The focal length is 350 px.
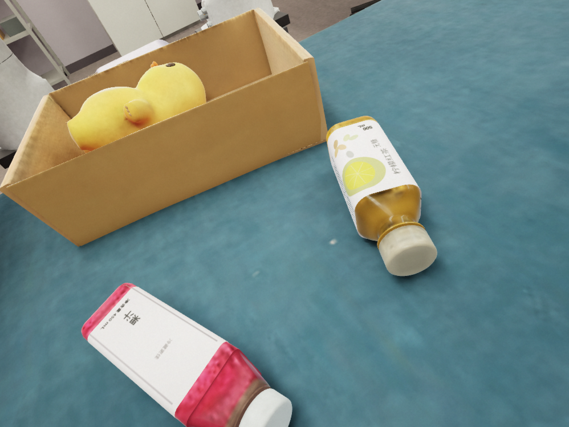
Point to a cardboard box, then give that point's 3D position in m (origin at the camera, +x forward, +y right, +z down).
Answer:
[259, 56], at (0.617, -0.043, -0.274)

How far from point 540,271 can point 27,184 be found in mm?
495

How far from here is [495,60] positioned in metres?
0.486

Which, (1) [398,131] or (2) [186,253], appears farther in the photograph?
(1) [398,131]

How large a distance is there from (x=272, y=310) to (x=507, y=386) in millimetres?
181

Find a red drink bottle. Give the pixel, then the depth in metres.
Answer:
(174, 342), 0.256 metres

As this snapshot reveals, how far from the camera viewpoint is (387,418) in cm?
24.0

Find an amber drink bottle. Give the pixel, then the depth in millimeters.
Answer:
[381, 188], 300 millimeters

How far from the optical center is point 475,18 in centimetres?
58.3

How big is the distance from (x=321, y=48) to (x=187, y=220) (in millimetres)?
441

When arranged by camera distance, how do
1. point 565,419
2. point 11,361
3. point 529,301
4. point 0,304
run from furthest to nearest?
point 0,304 → point 11,361 → point 529,301 → point 565,419

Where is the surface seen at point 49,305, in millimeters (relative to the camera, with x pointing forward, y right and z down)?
(401, -265, 104)

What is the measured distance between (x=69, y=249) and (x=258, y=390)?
1.168 ft

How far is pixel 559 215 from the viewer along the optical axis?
1.001ft

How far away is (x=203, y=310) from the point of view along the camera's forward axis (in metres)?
0.339

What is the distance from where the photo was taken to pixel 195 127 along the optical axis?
39.9cm

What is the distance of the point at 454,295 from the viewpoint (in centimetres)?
28.3

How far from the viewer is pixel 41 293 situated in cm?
41.8

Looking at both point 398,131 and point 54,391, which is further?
point 398,131

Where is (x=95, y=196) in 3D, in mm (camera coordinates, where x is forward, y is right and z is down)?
(418, -223, -20)
